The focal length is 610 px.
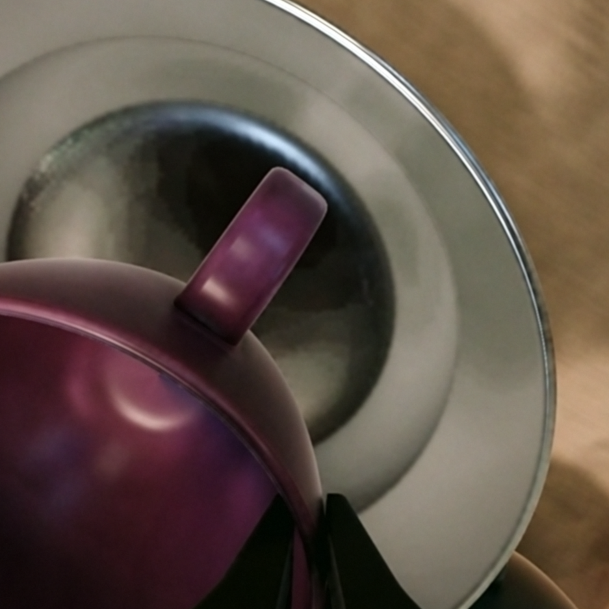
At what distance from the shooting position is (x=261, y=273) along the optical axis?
0.307ft

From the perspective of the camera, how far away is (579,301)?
18.3 cm

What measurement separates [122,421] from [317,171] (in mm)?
86

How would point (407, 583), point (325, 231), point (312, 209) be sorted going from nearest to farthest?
point (312, 209) → point (407, 583) → point (325, 231)

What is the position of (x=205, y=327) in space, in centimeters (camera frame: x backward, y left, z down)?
(-9.7, 1.6, 0.4)

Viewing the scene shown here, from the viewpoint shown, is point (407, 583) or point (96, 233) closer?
point (407, 583)

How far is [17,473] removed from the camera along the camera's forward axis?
0.495 feet

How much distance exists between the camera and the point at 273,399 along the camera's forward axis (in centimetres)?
9.8

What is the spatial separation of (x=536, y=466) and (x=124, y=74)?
127 millimetres

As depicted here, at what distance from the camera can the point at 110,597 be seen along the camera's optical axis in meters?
0.145

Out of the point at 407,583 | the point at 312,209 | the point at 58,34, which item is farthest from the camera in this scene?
the point at 407,583

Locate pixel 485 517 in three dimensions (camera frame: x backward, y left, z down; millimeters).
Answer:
(-135, -40, 47)

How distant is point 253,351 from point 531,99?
0.360 feet

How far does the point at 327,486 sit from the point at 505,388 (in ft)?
0.253

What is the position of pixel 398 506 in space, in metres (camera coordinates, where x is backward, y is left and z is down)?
(-0.166, -0.026, 0.055)

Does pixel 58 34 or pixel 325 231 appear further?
pixel 325 231

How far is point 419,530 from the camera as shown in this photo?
155mm

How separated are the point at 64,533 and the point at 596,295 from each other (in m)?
0.162

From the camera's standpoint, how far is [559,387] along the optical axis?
195 millimetres

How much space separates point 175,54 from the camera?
13.6 cm

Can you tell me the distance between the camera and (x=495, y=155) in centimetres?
16.9

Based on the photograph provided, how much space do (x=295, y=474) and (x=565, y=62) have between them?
13.1 cm

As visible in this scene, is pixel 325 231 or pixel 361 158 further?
pixel 325 231
